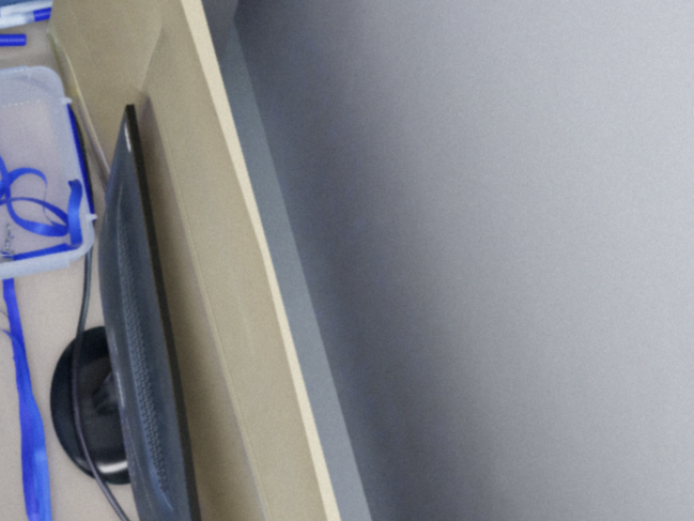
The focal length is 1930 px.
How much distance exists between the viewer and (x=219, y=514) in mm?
2234

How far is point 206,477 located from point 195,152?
0.47 metres

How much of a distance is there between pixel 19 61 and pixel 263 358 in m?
0.80

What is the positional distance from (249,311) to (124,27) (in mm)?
427

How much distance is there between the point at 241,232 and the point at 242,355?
0.506ft

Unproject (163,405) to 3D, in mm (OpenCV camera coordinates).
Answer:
(-198, 156, 2071)

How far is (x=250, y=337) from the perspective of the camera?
188.4 cm

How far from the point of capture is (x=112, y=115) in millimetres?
2291

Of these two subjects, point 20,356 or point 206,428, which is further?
point 20,356

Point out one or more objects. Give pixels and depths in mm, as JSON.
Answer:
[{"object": "black monitor", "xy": [114, 355], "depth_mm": 2202}]

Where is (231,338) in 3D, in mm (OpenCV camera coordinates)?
(-118, 79, 1961)

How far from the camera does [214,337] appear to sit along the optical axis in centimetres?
203.7

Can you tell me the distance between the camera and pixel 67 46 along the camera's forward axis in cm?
239.2

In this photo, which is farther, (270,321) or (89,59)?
(89,59)

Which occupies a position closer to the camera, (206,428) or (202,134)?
(202,134)

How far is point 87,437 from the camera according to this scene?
234.3 centimetres

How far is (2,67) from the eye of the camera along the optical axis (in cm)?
247.2

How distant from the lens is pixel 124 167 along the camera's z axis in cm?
214.4
